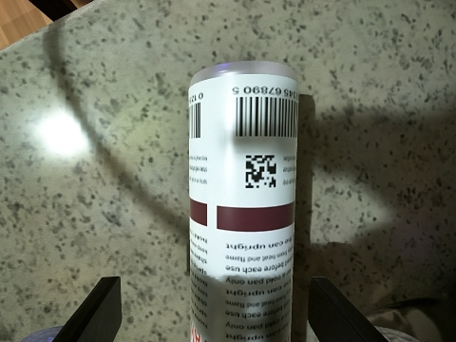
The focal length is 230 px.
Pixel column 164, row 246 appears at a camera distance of 6 inches.
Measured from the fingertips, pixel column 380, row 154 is 5 inches away.
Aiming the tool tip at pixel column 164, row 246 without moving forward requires 1 inch left and 0 inches up.
